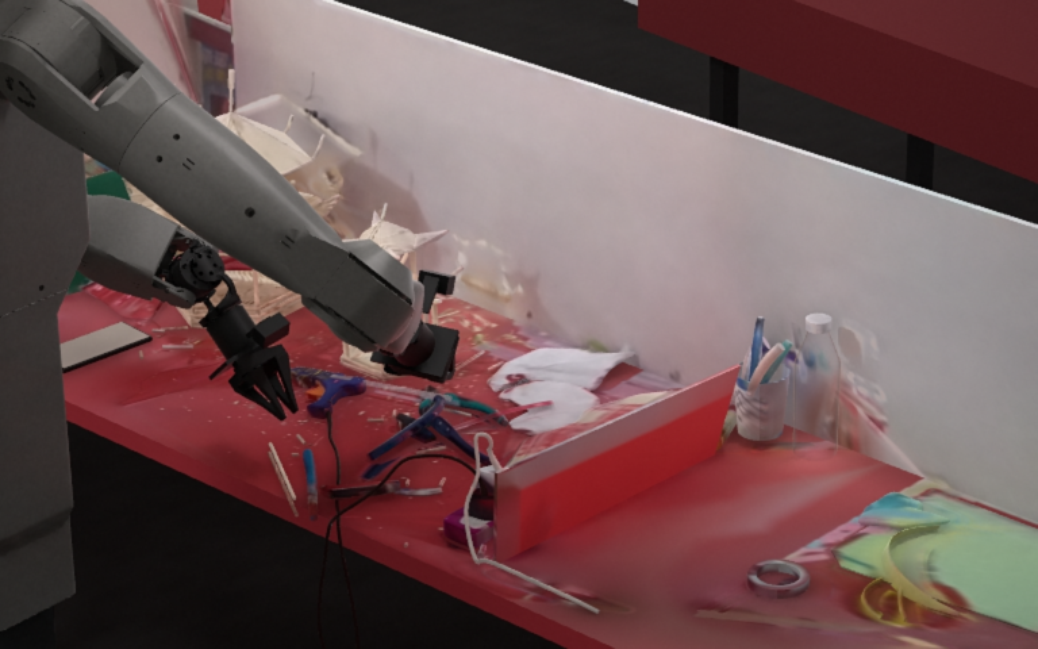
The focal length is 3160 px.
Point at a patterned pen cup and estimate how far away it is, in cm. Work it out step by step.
Location: (765, 415)
Edges: (754, 440), (767, 340)
Size in pixels = √((767 - 754)² + (440 - 340)²) = 101 px
Real size ≈ 13.3 cm
Depth = focal length · real size / size in pixels = 3160 · 13.3 / 101 = 416.1 cm
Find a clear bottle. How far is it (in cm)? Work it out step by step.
Location: (808, 371)
Edges: (793, 395), (839, 397)
Size in pixels = √((839 - 793)² + (397 - 395)²) = 46 px
Real size ≈ 5.9 cm
Depth = focal length · real size / size in pixels = 3160 · 5.9 / 46 = 405.3 cm
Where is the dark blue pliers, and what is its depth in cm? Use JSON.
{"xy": [437, 421], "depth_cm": 420.7}
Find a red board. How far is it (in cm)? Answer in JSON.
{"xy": [669, 446], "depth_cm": 406.3}
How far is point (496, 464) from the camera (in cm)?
394.0
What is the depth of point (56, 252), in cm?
373.5
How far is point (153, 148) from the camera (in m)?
3.408
